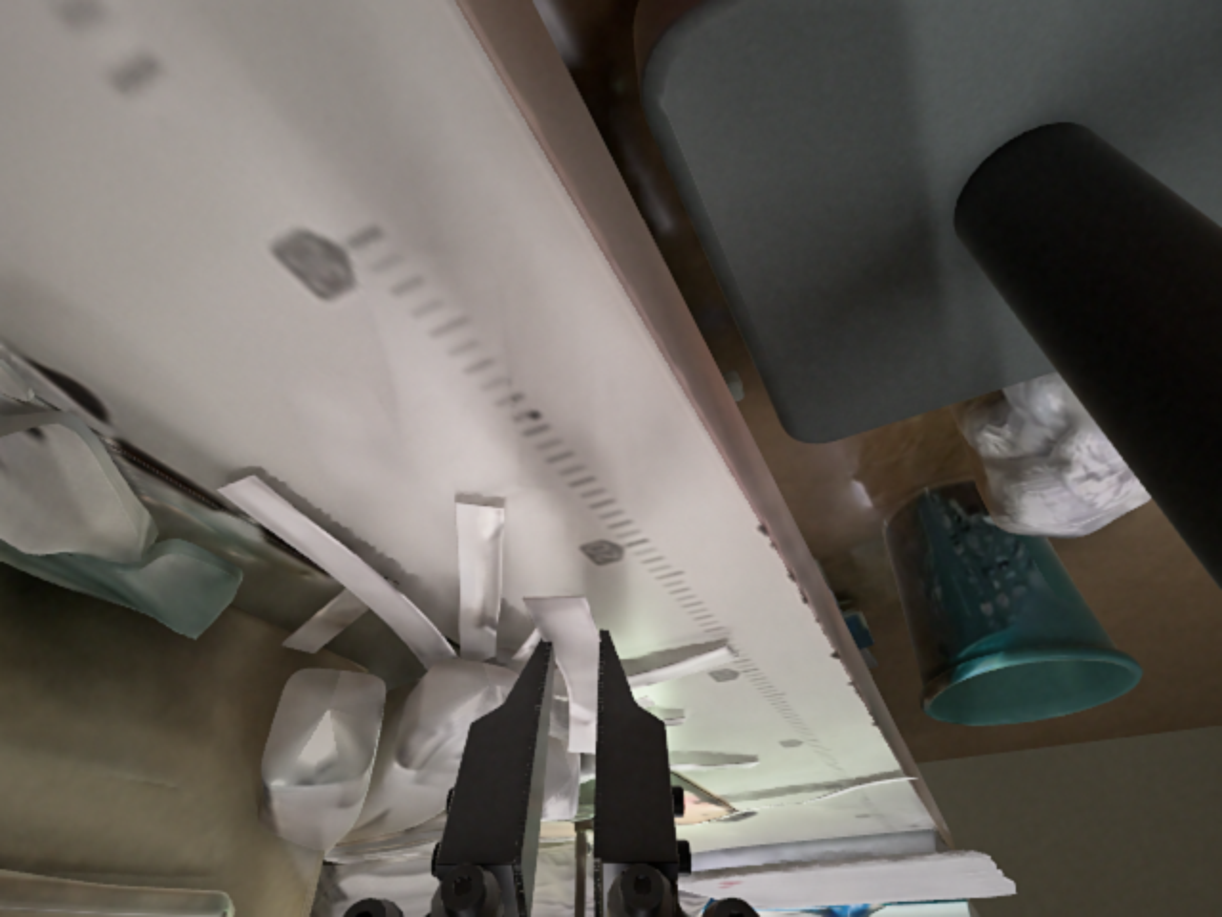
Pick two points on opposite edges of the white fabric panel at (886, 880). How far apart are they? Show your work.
Actual size ≈ 29.1 cm
Edge pixels: (688, 892), (1002, 874)
Size in pixels = √((1002 − 688)² + (892 − 874)²) = 315 px
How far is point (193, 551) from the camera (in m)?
0.149
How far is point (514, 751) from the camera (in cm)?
11.0
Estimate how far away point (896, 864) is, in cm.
48.3
